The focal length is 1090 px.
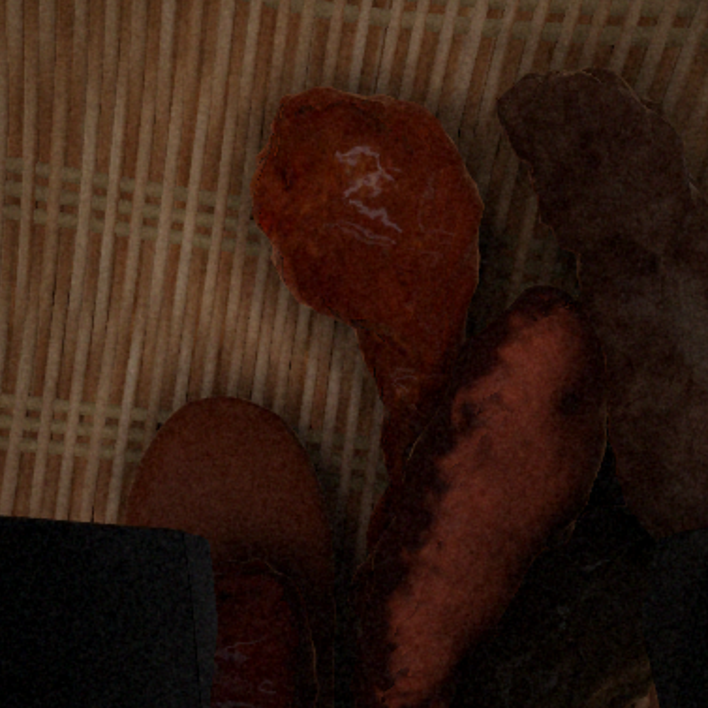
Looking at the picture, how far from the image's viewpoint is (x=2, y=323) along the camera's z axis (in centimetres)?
16.7

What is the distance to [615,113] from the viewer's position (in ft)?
0.455

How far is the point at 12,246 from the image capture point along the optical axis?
16.5cm

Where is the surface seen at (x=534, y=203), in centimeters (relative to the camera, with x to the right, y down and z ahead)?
(2.8, -2.3, 16.8)

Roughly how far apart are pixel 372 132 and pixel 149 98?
37mm

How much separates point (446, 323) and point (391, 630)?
0.143 ft

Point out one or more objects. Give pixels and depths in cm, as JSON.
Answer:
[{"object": "long reddish-brown meat", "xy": [690, 423], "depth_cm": 13.8}]

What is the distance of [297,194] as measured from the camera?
154 millimetres

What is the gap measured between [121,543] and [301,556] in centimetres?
9.5

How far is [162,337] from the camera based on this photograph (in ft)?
0.569

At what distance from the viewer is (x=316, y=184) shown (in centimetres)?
15.1

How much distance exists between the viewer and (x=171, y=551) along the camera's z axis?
8.2 centimetres

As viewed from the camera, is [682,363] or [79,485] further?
[79,485]

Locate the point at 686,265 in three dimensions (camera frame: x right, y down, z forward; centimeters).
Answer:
(4.5, -1.2, 14.6)

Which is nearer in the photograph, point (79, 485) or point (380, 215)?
point (380, 215)

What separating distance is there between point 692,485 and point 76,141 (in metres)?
0.100

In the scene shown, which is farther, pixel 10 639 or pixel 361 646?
pixel 361 646

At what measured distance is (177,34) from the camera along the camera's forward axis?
160mm
